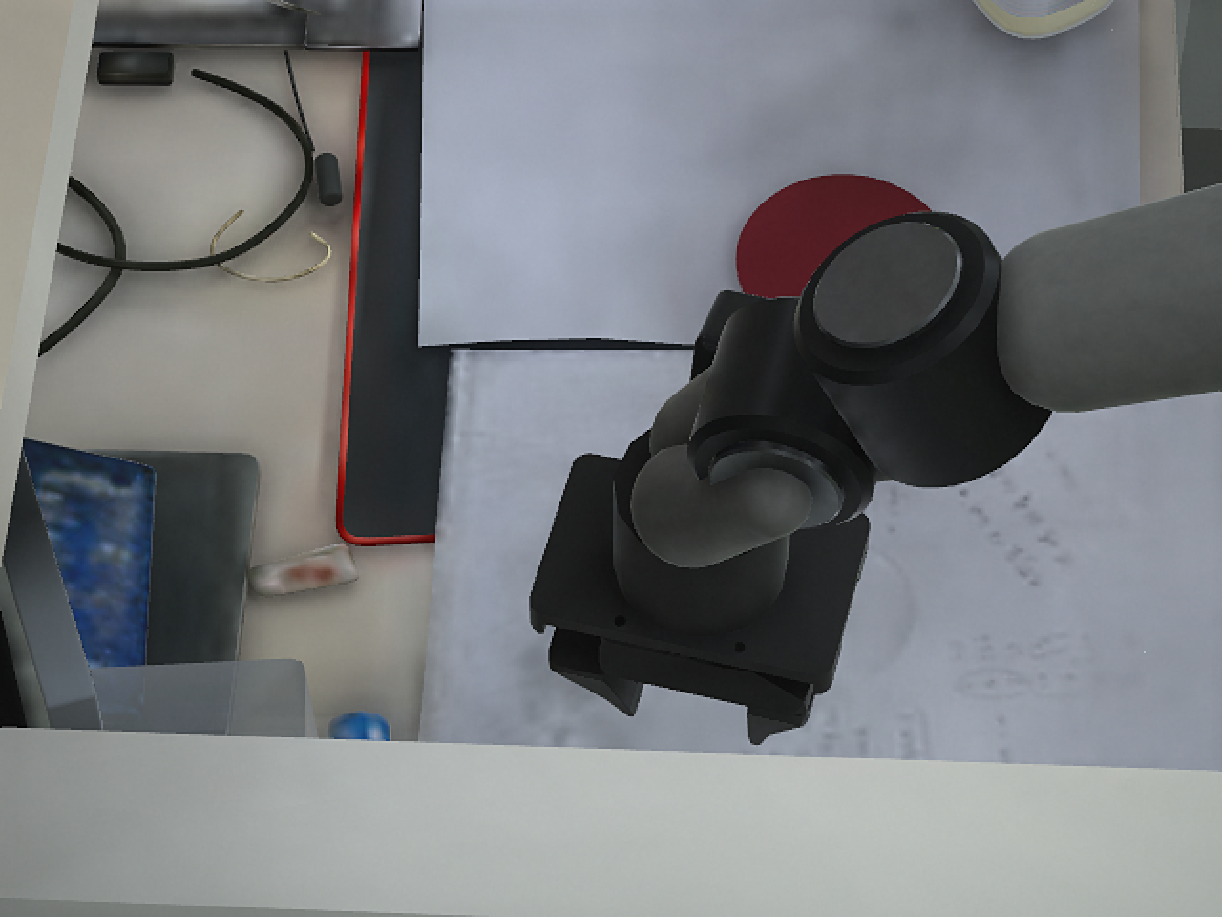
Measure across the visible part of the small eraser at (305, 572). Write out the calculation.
Actual size ≈ 4.1 cm
Edge pixels: (252, 586), (355, 560)
Size in pixels = sqrt((355 - 252)^2 + (586 - 560)^2) = 106 px
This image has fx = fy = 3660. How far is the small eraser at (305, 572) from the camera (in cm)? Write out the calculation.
Distance from the camera = focal length * actual size / size in pixels = 3660 * 4.1 / 106 = 141.6 cm
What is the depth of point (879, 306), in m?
1.047
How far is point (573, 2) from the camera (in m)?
1.561
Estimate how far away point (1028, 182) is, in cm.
149.9
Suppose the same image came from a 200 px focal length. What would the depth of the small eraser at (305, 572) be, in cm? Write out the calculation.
Distance from the camera = focal length * actual size / size in pixels = 200 * 4.1 / 106 = 7.7 cm
